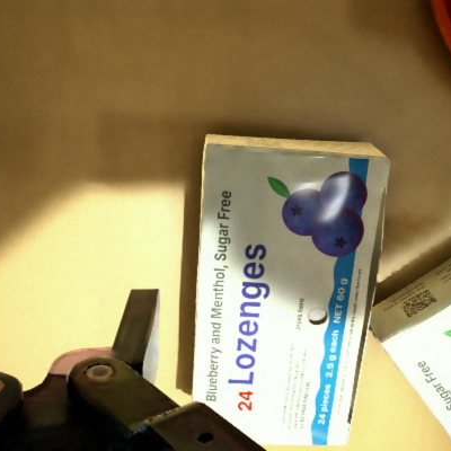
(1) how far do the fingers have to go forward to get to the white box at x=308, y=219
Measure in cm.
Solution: 5.3 cm
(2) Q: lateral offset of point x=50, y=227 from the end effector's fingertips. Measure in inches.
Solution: left by 3.8 in
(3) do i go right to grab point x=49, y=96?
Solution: no
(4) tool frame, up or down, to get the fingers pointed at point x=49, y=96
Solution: up
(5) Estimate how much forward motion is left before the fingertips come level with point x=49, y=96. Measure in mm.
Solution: 83 mm
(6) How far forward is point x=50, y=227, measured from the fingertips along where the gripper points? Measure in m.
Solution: 0.083 m
